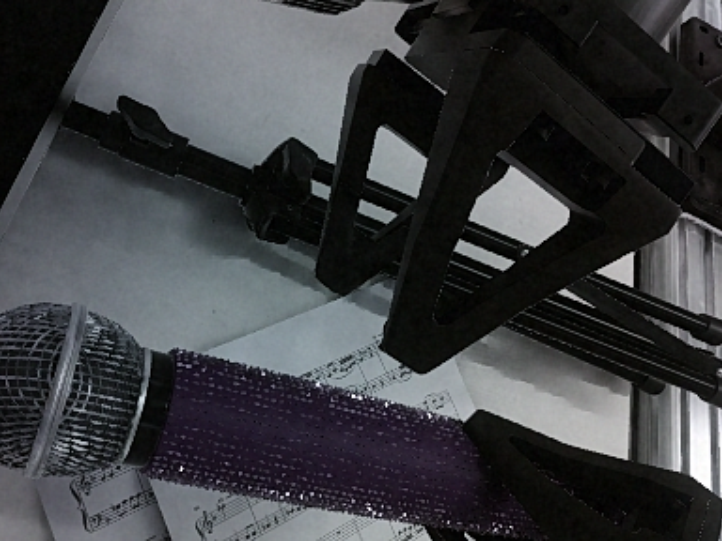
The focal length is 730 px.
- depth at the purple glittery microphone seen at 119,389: 199 mm.
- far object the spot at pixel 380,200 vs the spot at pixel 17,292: The spot at pixel 380,200.
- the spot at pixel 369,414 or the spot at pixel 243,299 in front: The spot at pixel 369,414.
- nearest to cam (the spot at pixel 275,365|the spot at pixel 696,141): The spot at pixel 696,141.
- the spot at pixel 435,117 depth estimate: 269 mm.
